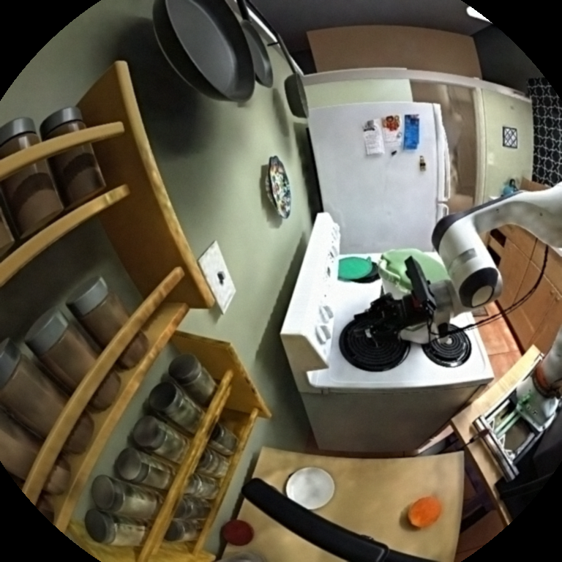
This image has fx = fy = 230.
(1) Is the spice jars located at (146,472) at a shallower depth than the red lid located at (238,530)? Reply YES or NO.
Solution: YES
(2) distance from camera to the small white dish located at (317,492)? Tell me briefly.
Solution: 36.8 centimetres, roughly.
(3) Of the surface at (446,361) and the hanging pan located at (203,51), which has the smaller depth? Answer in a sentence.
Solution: The hanging pan located at (203,51) is closest.
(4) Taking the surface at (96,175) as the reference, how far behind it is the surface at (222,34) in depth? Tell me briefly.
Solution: By about 13.1 centimetres.
